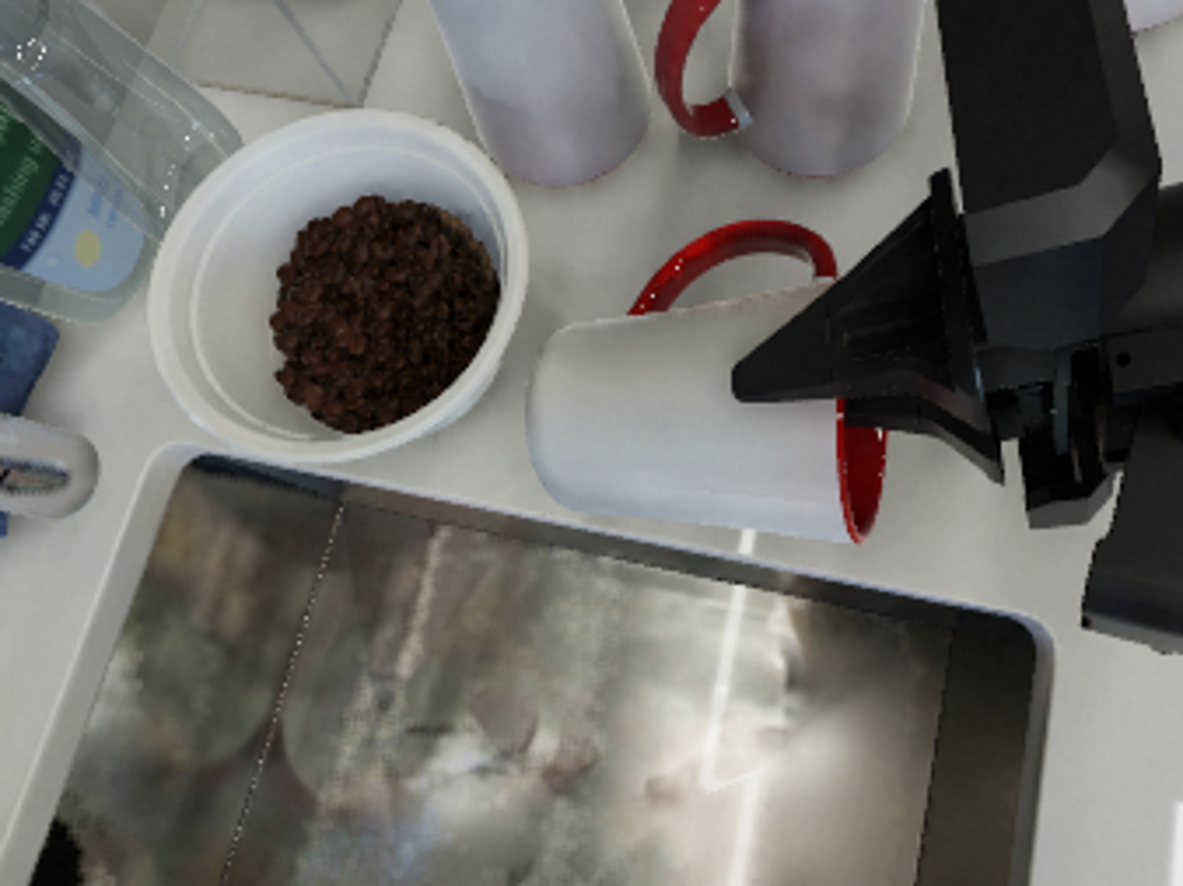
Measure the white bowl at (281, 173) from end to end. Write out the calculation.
Actual size ~ 15.5 cm
Edge pixels: (151, 285), (524, 285)
Apparent size = 524 - 151 = 373 px
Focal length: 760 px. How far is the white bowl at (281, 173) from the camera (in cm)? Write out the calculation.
Distance = focal length * actual size / apparent size = 760 * 15.5 / 373 = 31.6 cm
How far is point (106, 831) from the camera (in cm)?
37.4
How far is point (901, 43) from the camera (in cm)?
30.5
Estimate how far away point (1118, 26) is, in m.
0.117
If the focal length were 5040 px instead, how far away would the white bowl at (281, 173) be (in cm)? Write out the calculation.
Distance = focal length * actual size / apparent size = 5040 * 15.5 / 373 = 209.4 cm
